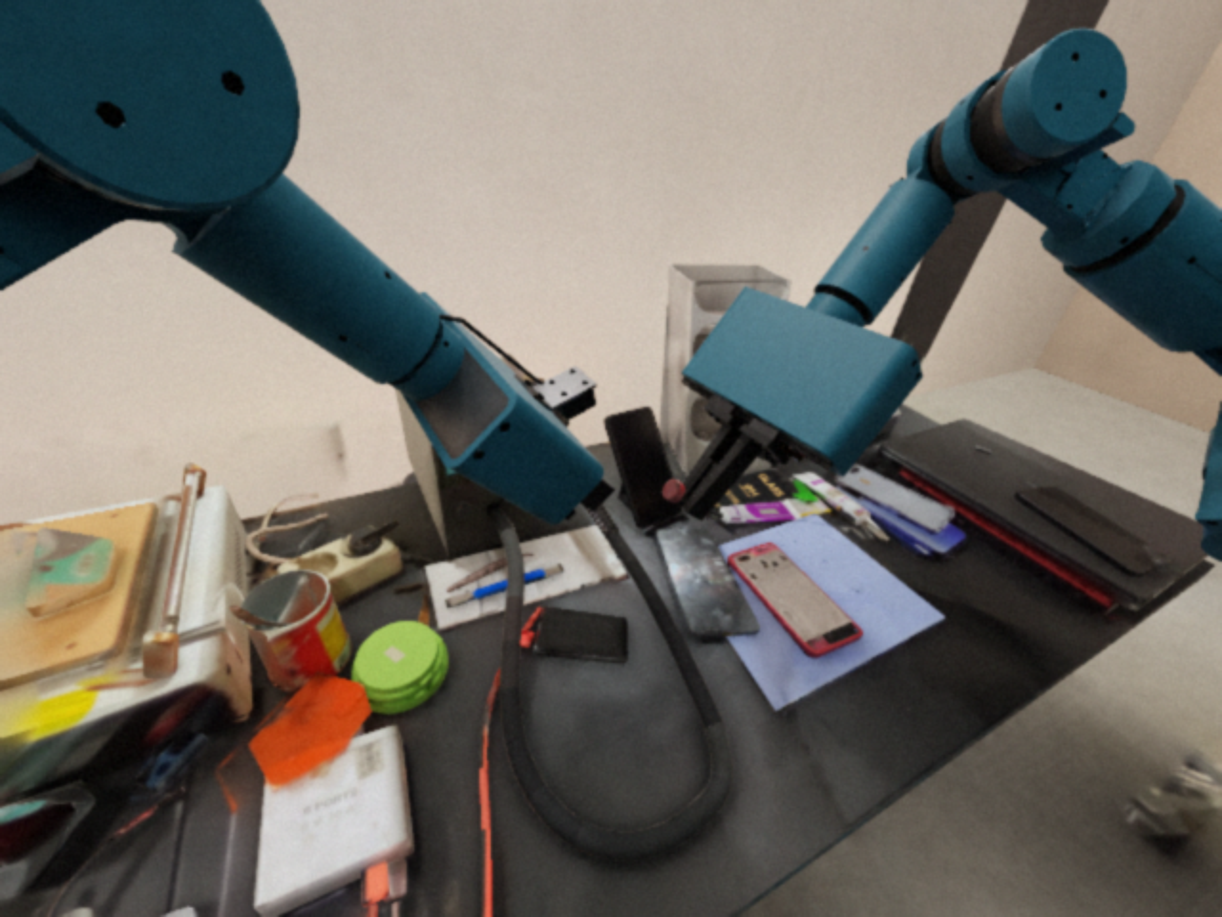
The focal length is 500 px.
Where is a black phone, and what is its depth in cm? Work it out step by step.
Location: (642, 478)
Endpoints: (626, 410), (660, 521)
Span in pixels = sqrt((660 - 626)^2 + (521 - 410)^2) = 116 px
Real span ≈ 15.2 cm
Depth = focal length * real span / span in pixels = 500 * 15.2 / 116 = 65.5 cm
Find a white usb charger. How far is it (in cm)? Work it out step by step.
Location: (306, 860)
Endpoints: (305, 773), (354, 880)
Span in pixels = sqrt((354 - 305)^2 + (880 - 773)^2) = 118 px
Real span ≈ 8.0 cm
Depth = focal length * real span / span in pixels = 500 * 8.0 / 118 = 33.9 cm
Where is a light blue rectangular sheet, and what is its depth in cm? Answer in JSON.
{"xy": [896, 608], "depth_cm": 56.6}
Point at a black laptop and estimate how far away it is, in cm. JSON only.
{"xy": [936, 459], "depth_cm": 75.9}
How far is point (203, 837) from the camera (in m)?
0.357
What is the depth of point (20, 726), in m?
0.346
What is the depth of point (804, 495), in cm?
73.2
